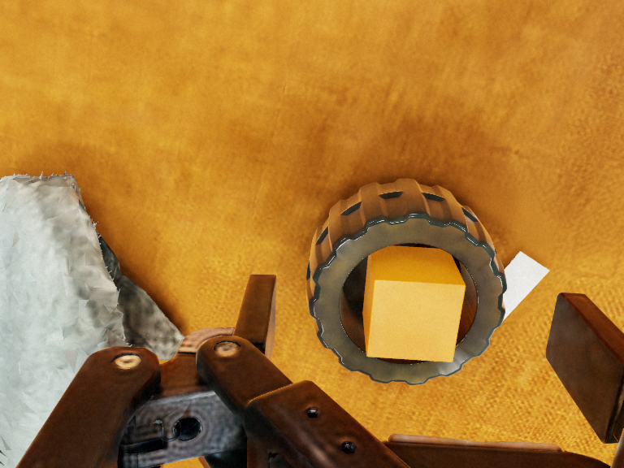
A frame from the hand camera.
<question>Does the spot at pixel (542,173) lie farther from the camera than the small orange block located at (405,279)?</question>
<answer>yep</answer>
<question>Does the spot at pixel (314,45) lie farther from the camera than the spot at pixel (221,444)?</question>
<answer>yep</answer>
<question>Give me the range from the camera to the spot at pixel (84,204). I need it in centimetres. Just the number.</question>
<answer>19.1</answer>
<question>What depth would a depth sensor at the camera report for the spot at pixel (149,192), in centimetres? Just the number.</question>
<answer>18.9</answer>
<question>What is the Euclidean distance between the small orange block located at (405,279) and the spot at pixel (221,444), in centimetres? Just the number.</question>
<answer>6.8</answer>
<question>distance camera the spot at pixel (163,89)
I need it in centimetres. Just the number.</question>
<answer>17.6</answer>
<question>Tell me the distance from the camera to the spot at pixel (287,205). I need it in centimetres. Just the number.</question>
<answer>18.9</answer>
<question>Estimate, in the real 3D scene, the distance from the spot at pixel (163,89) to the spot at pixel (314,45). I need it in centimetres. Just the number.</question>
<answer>4.9</answer>
